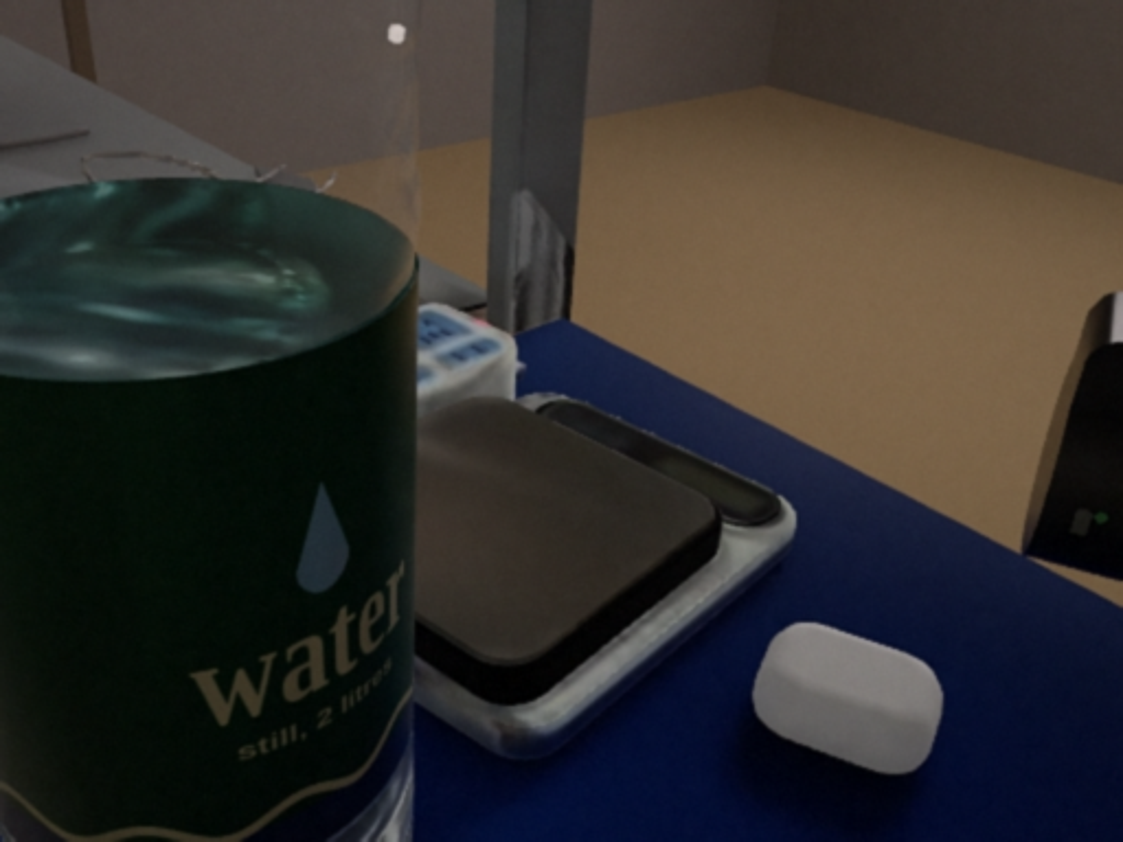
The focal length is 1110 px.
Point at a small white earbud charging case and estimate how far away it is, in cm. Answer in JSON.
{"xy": [806, 667], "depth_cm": 37.4}
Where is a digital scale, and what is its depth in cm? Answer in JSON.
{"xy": [542, 639], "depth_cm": 36.0}
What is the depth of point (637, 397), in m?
0.580
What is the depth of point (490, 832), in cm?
33.7
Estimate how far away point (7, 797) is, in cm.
23.2
